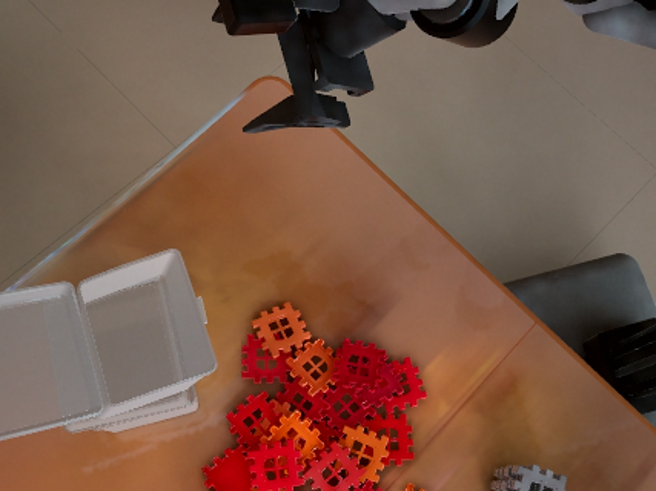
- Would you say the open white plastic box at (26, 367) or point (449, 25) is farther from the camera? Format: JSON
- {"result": "open white plastic box at (26, 367)"}
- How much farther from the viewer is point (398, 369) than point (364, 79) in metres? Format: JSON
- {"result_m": 0.283}
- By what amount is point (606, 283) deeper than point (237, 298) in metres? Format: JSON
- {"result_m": 0.628}
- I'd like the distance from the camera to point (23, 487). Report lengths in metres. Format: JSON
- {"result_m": 0.781}
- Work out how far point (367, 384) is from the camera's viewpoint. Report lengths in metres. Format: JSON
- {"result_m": 0.818}
